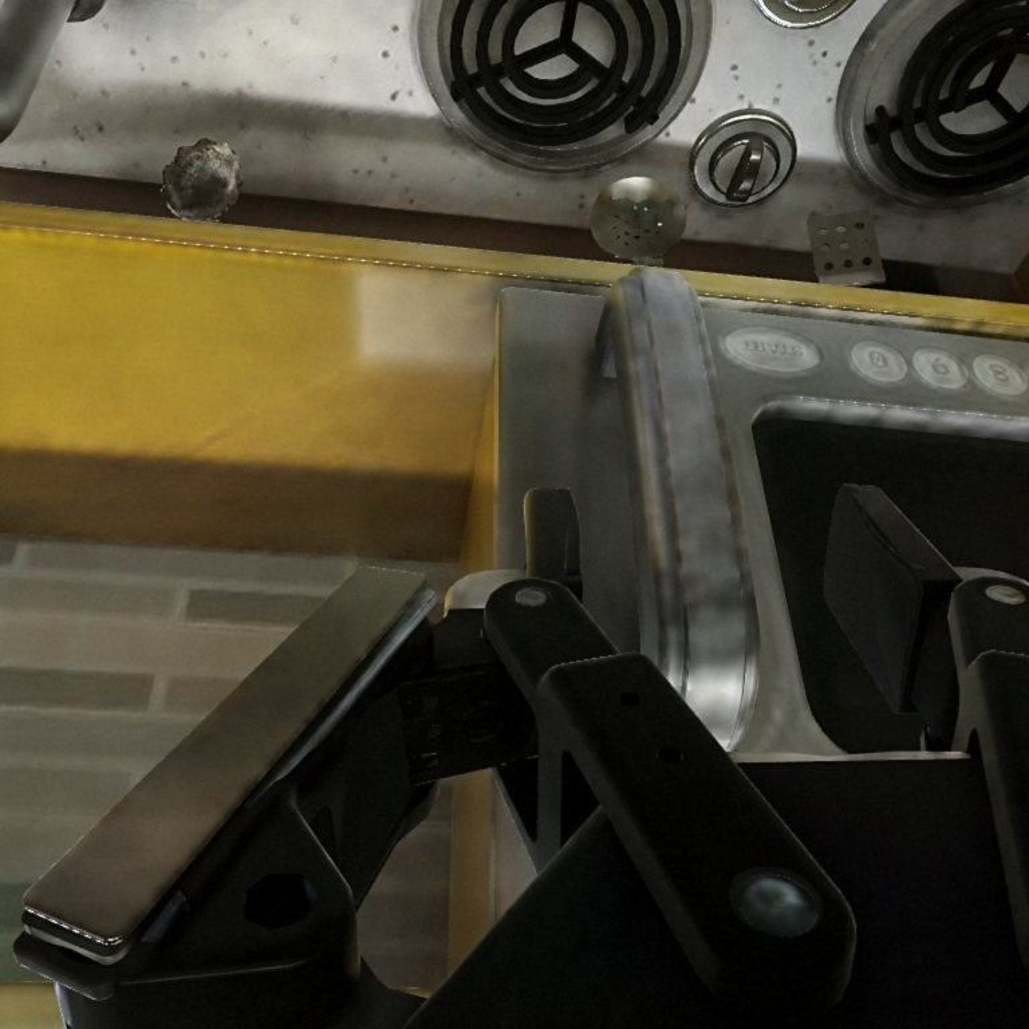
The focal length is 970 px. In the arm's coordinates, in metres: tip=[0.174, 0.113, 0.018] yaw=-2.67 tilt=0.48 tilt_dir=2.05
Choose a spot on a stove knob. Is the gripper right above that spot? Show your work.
Stove knob: at (741, 178)
Where the gripper would land: (660, 281)
Offset right in the picture ~ 0.082 m
Offset up in the picture ~ -0.143 m (measured in the arm's xy plane; from this camera angle, the point appears above the landing spot)
Picture right, in the arm's axes = (cos(yaw), sin(yaw)) = (cos(-2.67), sin(-2.67)) = (-0.891, -0.454)
Picture up, in the arm's axes = (-sin(yaw), cos(yaw)) = (0.454, -0.891)
Move = offset right * picture right + offset up * picture up = 0.082 * (-0.891, -0.454) + (-0.143) * (0.454, -0.891) = (-0.138, 0.090) m
New position = tip + move = (0.174, 0.113) + (-0.138, 0.090) = (0.036, 0.203) m
Distance to move = sqrt((-0.138)**2 + 0.090**2) = 0.165 m
Lined up (within 0.02 m)? 0.165 >= 0.02, so no
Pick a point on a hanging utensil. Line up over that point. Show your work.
Hanging utensil: at (846, 220)
Where the gripper would land: (660, 281)
Offset right in the picture ~ 0.123 m
Offset up in the picture ~ -0.136 m (measured in the arm's xy plane; from this camera angle, the point appears above the landing spot)
Picture right, in the arm's axes = (cos(yaw), sin(yaw)) = (cos(-2.67), sin(-2.67)) = (-0.891, -0.454)
Picture up, in the arm's axes = (-sin(yaw), cos(yaw)) = (0.454, -0.891)
Move = offset right * picture right + offset up * picture up = 0.123 * (-0.891, -0.454) + (-0.136) * (0.454, -0.891) = (-0.171, 0.065) m
New position = tip + move = (0.174, 0.113) + (-0.171, 0.065) = (0.003, 0.178) m
Distance to move = sqrt((-0.171)**2 + 0.065**2) = 0.183 m
Lined up to begin with (within 0.02 m)? 0.183 >= 0.02, so no
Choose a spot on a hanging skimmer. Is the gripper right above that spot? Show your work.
Hanging skimmer: at (612, 197)
Where the gripper would land: (660, 281)
Offset right in the picture ~ 0.014 m (measured in the arm's xy plane; from this camera angle, the point appears left of the landing spot)
Offset up in the picture ~ -0.126 m (measured in the arm's xy plane; from this camera angle, the point appears above the landing spot)
Picture right, in the arm's axes = (cos(yaw), sin(yaw)) = (cos(-2.67), sin(-2.67)) = (-0.891, -0.454)
Picture up, in the arm's axes = (-sin(yaw), cos(yaw)) = (0.454, -0.891)
Move = offset right * picture right + offset up * picture up = 0.014 * (-0.891, -0.454) + (-0.126) * (0.454, -0.891) = (-0.070, 0.106) m
New position = tip + move = (0.174, 0.113) + (-0.070, 0.106) = (0.104, 0.219) m
Distance to move = sqrt((-0.070)**2 + 0.106**2) = 0.127 m
Lined up (within 0.02 m)? 0.127 >= 0.02, so no
